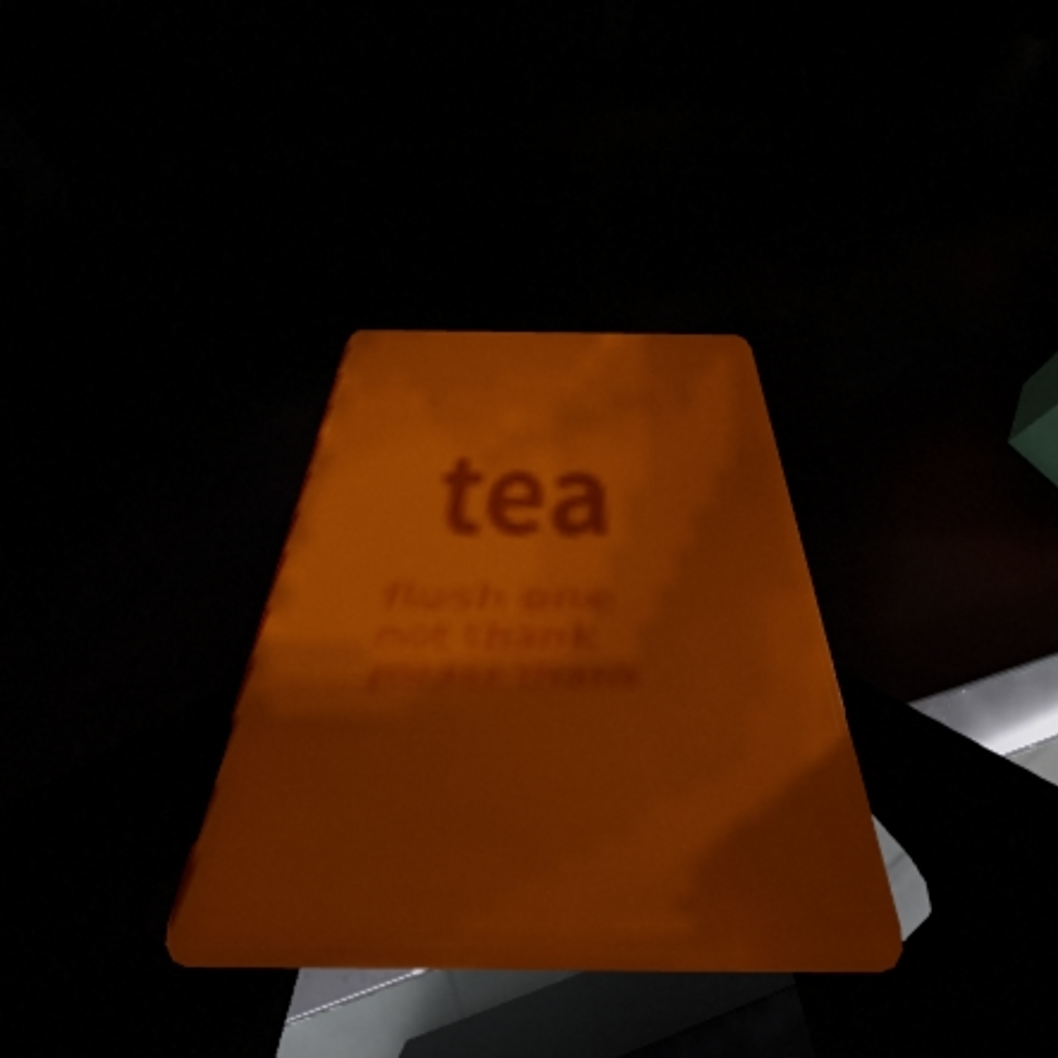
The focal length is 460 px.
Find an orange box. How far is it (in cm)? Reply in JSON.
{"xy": [586, 782], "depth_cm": 5.6}
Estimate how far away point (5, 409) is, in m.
0.185
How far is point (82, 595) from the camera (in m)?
0.151
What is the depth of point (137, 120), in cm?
27.1
